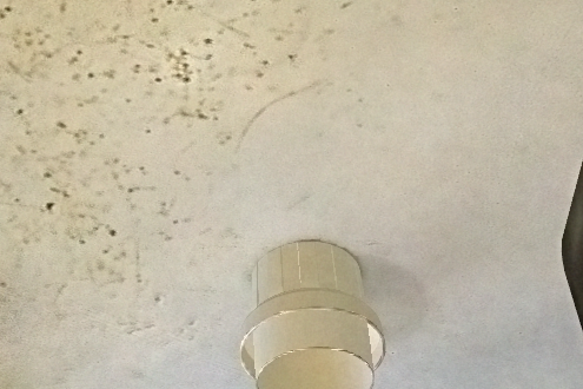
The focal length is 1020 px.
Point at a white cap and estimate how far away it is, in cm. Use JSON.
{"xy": [332, 357], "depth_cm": 53.3}
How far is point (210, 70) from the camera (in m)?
0.455
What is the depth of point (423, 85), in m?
0.460
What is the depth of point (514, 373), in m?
0.597
